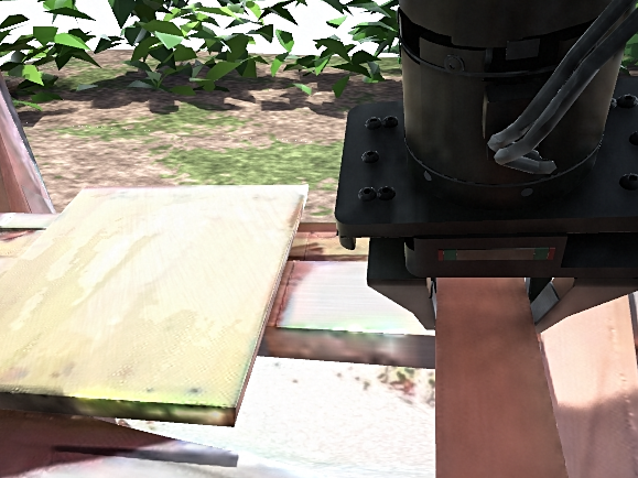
**Question:** Which is the more distant of pixel (160,286) and pixel (464,291)?
**Answer:** pixel (160,286)

**Question:** Which is the more distant of the pale board at (121,303) and pixel (198,195)?
**Answer:** pixel (198,195)

**Question:** Which is the more distant of pixel (584,194) and pixel (447,58)?
**Answer:** pixel (584,194)

**Question:** For this image, determine the depth of pixel (516,6). Answer in mm.
**Answer:** 135

